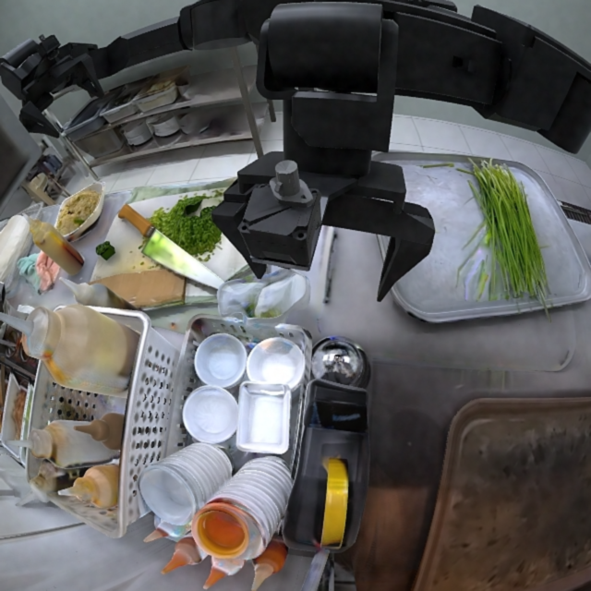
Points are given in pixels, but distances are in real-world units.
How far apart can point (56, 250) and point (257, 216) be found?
1.847ft

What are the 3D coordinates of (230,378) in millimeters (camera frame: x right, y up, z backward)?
(-86, -110, -368)

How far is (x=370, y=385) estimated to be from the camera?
35.7 centimetres

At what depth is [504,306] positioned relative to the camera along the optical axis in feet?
1.200

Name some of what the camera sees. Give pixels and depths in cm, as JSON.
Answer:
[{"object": "black tape dispenser", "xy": [339, 414], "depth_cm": 27.3}, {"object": "square dish", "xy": [265, 410], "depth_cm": 32.9}, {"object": "squeeze bottle", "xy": [110, 350], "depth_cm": 23.0}, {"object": "translucent plastic bag", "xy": [260, 301], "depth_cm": 38.2}]

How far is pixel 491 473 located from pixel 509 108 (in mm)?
424

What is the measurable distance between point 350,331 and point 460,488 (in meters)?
0.273

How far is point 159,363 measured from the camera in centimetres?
30.1

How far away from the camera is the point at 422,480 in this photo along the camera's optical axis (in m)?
0.294

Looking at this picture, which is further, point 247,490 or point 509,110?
point 247,490

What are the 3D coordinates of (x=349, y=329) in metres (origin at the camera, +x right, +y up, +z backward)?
(0.074, -0.046, -0.393)

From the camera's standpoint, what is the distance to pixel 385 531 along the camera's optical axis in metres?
0.270

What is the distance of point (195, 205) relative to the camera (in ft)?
1.668

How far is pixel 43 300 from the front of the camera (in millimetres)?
487

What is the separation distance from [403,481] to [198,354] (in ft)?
1.046

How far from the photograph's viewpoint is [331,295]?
0.418 m

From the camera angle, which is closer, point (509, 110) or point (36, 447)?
point (509, 110)
